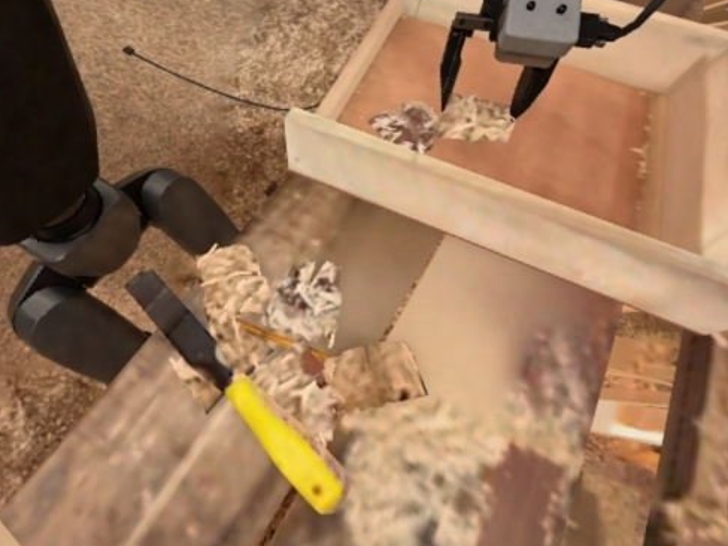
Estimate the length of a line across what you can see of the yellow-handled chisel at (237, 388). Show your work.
True size ≈ 26.2 cm
Edge pixels: (135, 275), (342, 503)
Size in pixels = √((342 - 135)² + (503 - 275)²) = 308 px
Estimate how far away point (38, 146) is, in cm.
29.6
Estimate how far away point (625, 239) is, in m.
0.292
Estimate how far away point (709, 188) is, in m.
0.347
